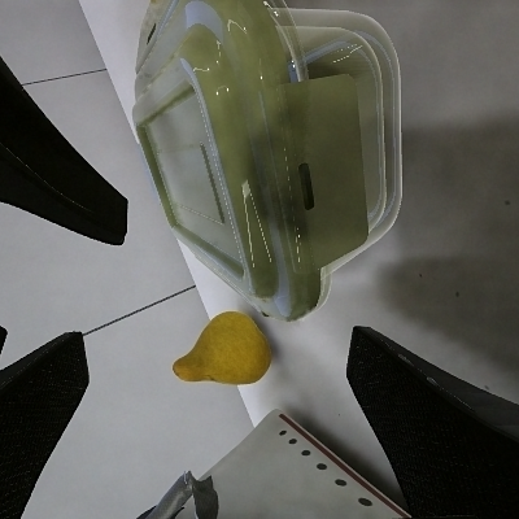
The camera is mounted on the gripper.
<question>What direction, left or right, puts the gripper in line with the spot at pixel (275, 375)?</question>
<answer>Right</answer>
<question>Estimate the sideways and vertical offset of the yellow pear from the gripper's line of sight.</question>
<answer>0.8 cm right, 10.5 cm down</answer>
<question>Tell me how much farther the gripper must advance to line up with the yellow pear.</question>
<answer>13.8 cm</answer>
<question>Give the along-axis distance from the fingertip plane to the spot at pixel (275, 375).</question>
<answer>17.2 cm</answer>
